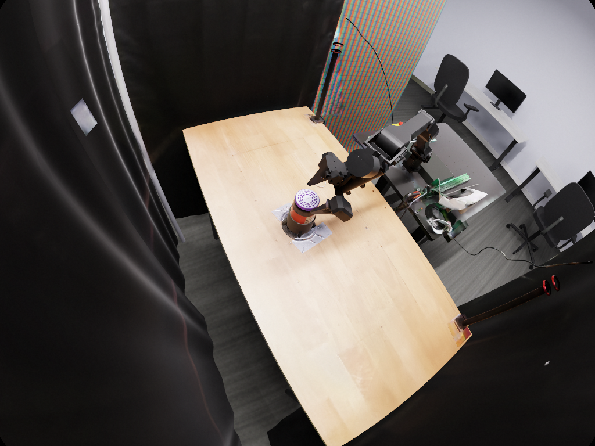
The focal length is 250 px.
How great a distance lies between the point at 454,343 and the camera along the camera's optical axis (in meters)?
0.642

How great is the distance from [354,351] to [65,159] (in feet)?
2.359

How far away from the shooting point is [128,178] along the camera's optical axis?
0.700m

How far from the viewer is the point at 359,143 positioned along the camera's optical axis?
108.6 centimetres

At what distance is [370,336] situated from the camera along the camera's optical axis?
625 mm

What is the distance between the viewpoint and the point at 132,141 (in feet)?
2.636

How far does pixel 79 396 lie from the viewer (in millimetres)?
132

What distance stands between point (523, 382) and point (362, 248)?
596mm

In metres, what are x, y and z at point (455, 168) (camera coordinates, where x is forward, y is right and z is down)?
(1.164, 0.858, -0.295)

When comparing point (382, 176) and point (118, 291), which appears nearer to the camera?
point (118, 291)

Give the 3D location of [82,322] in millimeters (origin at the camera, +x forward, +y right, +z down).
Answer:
(194, -238, 110)

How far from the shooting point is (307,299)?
2.147ft

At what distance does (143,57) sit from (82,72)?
1.184 ft

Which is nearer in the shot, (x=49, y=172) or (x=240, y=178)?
(x=49, y=172)

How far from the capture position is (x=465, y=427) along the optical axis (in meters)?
0.305

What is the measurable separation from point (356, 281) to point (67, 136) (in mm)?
734
